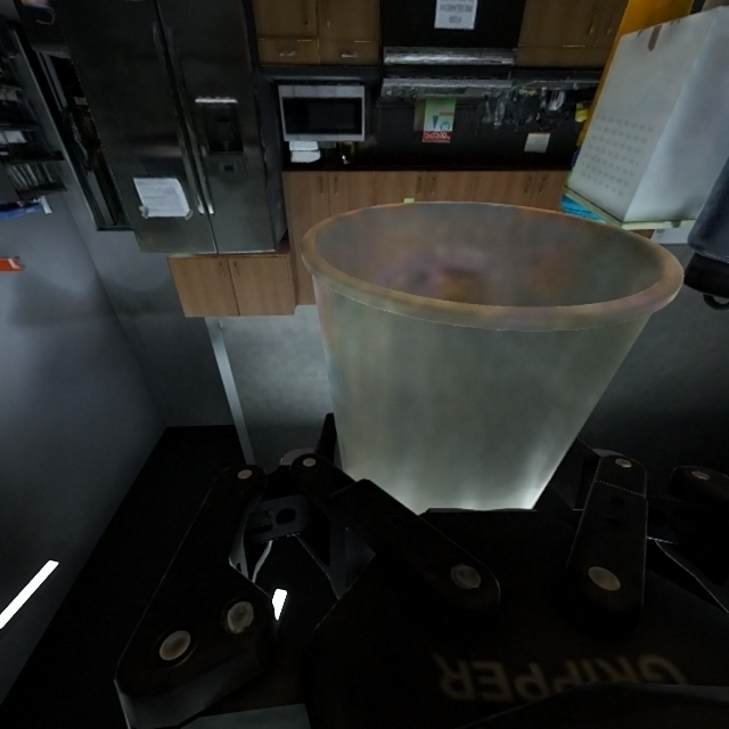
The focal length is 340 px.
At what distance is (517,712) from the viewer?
33 millimetres

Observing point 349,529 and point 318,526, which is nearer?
point 349,529

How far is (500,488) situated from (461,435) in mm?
27

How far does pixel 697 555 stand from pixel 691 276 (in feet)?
1.082

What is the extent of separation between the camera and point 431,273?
0.149 meters

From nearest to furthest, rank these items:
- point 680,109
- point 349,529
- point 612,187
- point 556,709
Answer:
point 556,709 → point 349,529 → point 680,109 → point 612,187

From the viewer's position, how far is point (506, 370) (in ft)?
0.225

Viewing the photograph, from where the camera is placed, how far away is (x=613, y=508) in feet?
0.262

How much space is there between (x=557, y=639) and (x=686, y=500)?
0.238ft

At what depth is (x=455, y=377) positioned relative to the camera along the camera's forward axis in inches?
2.82

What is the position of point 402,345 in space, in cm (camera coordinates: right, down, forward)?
(0.8, -0.4, 7.2)

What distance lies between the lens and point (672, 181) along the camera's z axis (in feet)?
1.099

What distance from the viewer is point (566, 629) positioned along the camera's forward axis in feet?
0.196

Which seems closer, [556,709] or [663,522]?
[556,709]

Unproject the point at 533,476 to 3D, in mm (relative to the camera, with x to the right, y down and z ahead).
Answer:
(48, 32, 97)

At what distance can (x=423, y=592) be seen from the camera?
0.064 metres

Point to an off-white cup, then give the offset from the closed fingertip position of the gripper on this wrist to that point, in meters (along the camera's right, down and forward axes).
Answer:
(485, 335), offset (-0.009, -0.032, -0.101)

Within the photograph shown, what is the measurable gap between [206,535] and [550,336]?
0.277 feet
